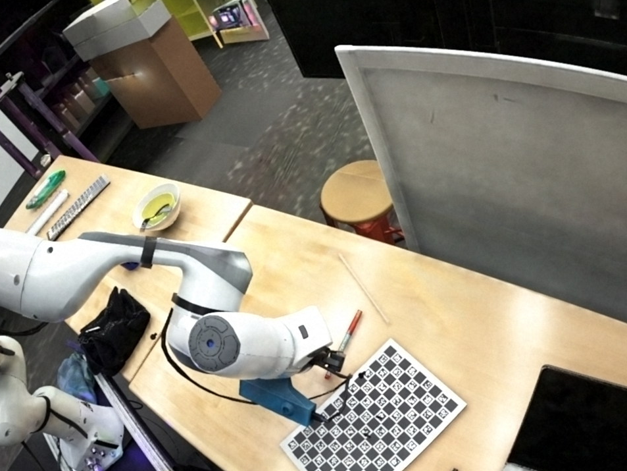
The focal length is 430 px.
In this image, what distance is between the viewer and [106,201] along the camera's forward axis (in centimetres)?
151.8

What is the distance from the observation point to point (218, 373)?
49.2cm

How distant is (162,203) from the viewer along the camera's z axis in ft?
4.239

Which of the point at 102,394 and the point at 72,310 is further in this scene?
the point at 102,394

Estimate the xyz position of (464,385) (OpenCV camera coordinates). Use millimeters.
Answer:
(274, 267, 705)

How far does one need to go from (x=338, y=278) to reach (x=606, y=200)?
0.584 m

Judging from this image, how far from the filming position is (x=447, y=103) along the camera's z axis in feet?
2.340

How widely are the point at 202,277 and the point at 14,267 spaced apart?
260mm

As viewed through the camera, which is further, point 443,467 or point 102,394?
point 102,394

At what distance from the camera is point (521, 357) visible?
0.694 meters

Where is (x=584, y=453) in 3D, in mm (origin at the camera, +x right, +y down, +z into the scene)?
(414, 325, 498)

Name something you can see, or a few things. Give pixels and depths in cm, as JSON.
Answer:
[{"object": "black cloth", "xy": [104, 337], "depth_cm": 99.6}]

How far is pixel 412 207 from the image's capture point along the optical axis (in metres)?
1.058

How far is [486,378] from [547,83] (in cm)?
51.2

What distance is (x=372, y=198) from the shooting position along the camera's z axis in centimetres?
137.3

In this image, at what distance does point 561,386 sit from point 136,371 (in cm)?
94.7

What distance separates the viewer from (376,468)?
66.2 cm

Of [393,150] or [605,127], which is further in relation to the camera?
[393,150]
